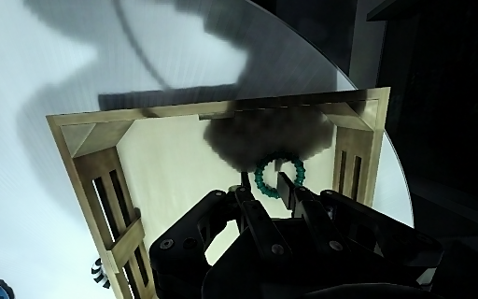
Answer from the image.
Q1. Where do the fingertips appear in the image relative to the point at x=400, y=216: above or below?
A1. Above

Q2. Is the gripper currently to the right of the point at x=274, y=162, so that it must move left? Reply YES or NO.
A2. NO

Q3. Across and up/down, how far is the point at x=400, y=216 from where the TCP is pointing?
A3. Right: 0.208 m, down: 0.076 m

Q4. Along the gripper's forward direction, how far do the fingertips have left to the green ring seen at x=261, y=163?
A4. 0.019 m

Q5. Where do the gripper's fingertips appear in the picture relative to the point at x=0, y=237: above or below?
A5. Above

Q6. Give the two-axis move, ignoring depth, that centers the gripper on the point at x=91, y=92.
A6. Left: 0.189 m, up: 0.091 m

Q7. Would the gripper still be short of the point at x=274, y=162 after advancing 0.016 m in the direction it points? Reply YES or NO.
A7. YES

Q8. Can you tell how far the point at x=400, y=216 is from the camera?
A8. 0.221 m

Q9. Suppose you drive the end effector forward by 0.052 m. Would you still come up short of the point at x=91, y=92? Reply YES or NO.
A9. NO

